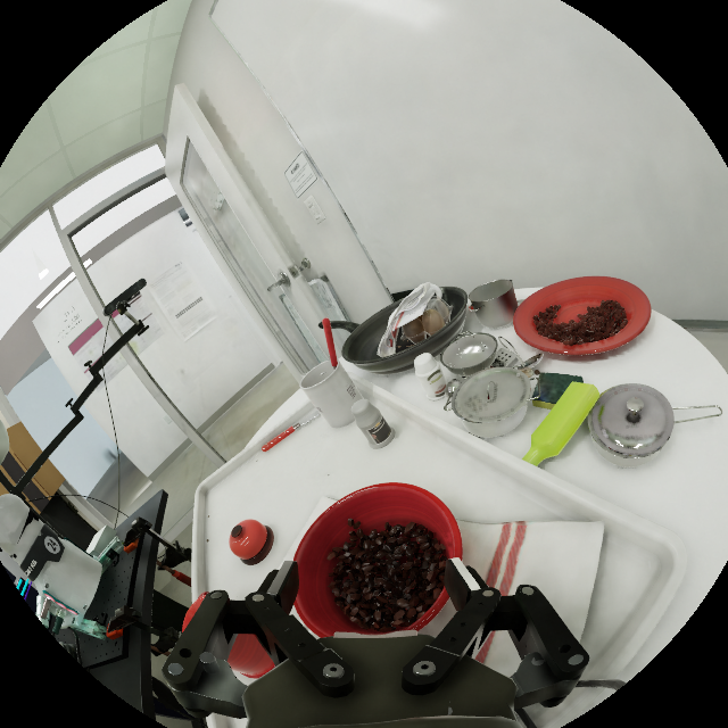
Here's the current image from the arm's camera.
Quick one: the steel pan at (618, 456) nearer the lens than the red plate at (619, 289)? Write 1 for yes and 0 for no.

1

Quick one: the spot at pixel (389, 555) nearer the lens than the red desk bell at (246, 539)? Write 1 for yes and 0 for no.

1

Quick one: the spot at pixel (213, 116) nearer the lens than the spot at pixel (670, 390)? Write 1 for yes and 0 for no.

0

